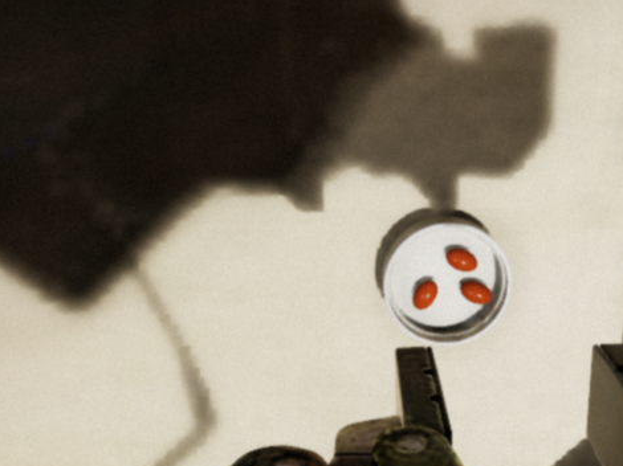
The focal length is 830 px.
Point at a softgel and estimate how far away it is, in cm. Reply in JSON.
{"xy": [426, 287], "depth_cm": 26.1}
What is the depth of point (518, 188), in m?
0.260
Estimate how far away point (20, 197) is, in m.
0.258
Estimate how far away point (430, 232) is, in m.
0.262
